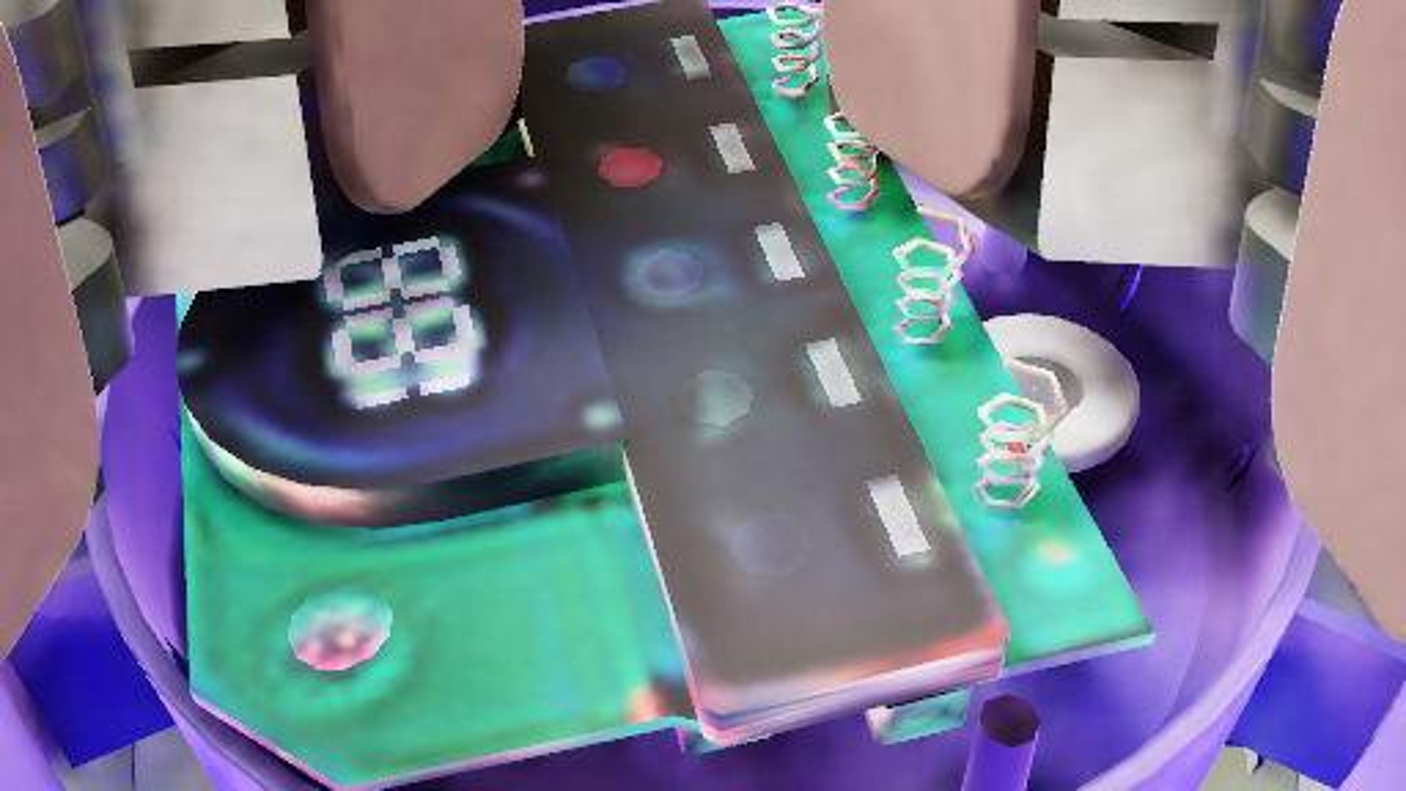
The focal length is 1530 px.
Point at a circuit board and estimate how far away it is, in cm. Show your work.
Location: (674, 413)
Edges: (181, 426), (998, 351)
Span in the image = √((998 - 181)² + (426 - 351)²) = 820 px
True span ≈ 6.6 cm
Distance = focal length · true span / span in the image = 1530 · 6.6 / 820 = 12.3 cm
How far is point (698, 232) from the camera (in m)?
0.133
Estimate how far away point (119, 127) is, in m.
0.103
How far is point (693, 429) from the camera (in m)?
0.117
